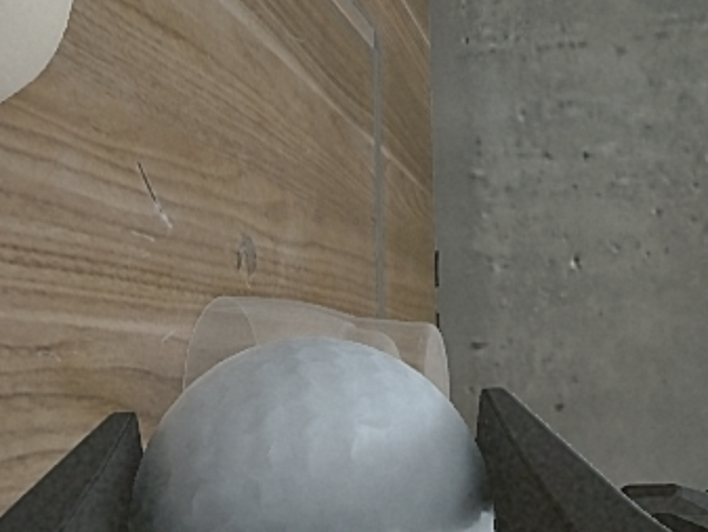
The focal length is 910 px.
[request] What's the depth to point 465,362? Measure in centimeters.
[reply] roughly 95.0 centimeters
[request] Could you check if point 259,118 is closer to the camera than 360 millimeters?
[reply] no
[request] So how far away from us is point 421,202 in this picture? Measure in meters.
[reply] roughly 0.912 meters
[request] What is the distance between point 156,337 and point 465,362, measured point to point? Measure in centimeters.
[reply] roughly 60.1 centimeters
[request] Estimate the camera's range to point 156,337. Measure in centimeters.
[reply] roughly 38.7 centimeters
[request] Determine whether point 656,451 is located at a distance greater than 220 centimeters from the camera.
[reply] no
